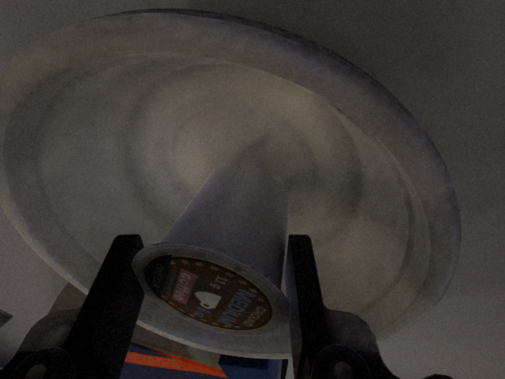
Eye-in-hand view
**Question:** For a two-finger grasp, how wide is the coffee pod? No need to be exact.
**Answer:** 2 in

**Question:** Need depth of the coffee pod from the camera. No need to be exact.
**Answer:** 3 in

